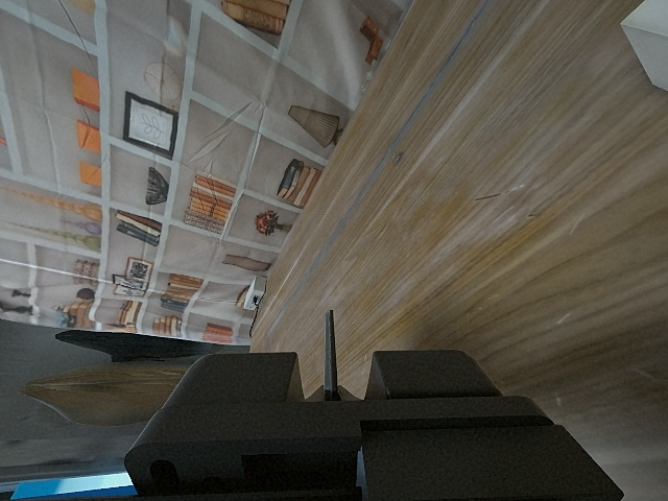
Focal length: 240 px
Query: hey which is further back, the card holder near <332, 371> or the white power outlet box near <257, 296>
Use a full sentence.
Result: When the card holder near <332, 371> and the white power outlet box near <257, 296> are compared by camera distance, the farther is the white power outlet box.
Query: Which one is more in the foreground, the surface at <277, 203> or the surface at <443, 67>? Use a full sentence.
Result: In the depth comparison of the surface at <277, 203> and the surface at <443, 67>, the closer one is the surface at <443, 67>.
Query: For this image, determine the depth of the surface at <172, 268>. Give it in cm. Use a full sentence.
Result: From where the picture was taken, the surface at <172, 268> is about 80.8 centimetres away.
